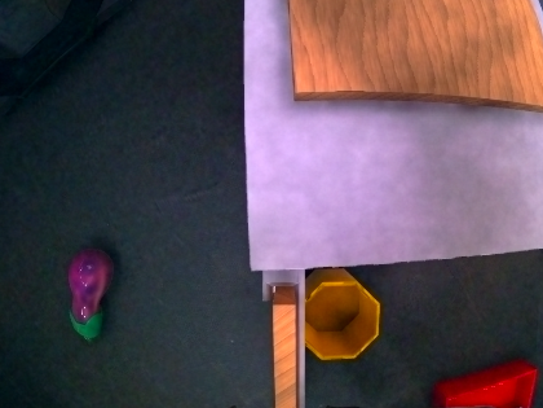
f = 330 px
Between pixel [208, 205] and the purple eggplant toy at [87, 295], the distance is 4.9 inches.
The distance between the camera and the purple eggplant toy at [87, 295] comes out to 9.1 inches.
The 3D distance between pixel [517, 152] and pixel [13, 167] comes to 15.4 inches.
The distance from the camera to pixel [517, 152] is 3.4 inches.
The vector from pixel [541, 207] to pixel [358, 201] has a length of 2.5 inches.
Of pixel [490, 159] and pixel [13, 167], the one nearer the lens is pixel [490, 159].
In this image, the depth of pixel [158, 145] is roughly 10.4 inches.
